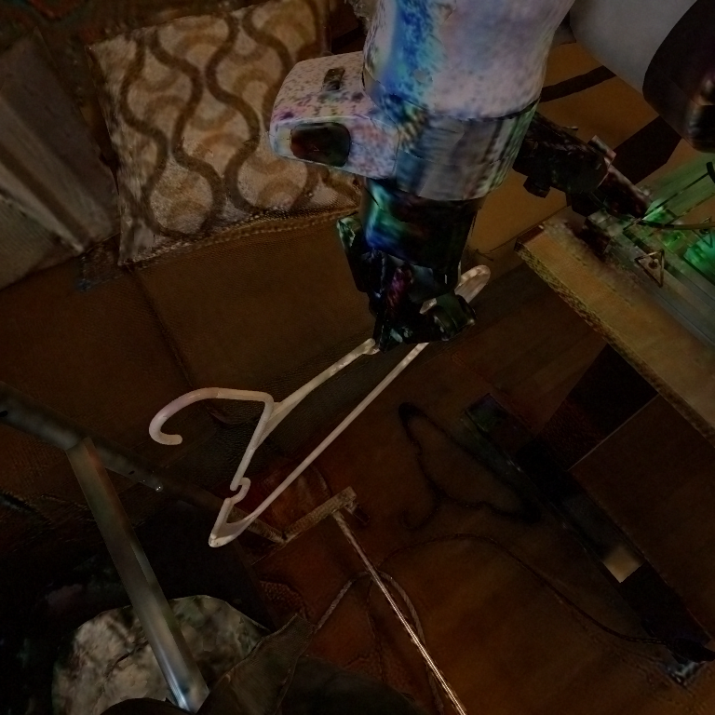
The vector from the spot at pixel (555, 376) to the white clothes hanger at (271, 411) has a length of 42.7in.
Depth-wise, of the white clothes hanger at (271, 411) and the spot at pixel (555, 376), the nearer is the white clothes hanger at (271, 411).
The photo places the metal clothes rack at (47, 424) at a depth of 14.9in.
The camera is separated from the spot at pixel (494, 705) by 41.2in.
